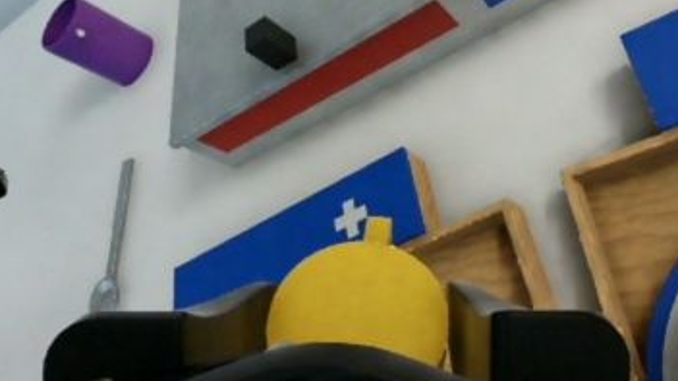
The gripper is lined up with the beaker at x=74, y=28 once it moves 23 centimetres left and 12 centimetres up.
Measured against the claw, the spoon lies left.
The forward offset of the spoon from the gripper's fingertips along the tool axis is 20 centimetres.
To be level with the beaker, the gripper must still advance 27 centimetres.
